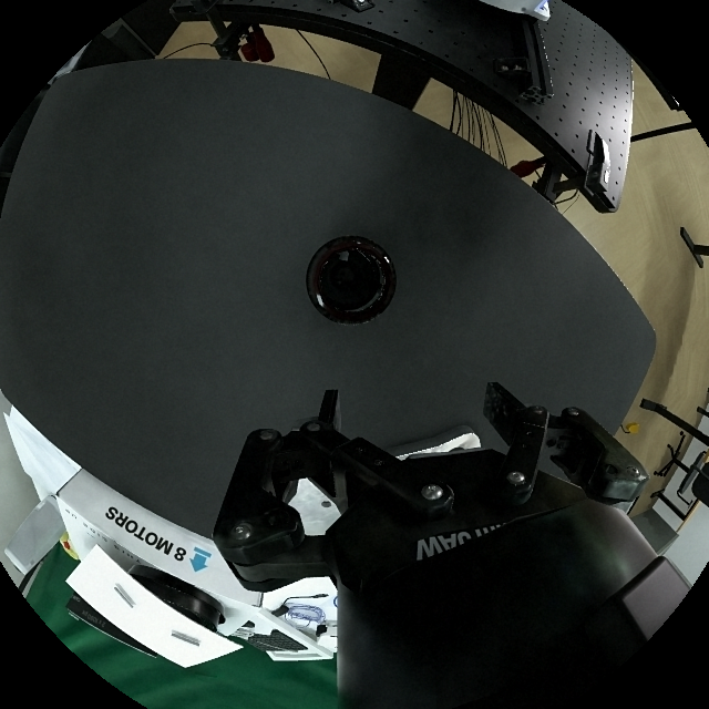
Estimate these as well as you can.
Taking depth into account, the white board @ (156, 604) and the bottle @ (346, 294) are 0.556 metres apart.
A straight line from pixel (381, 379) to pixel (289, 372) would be 0.100 metres long.
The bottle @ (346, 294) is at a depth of 0.277 metres.
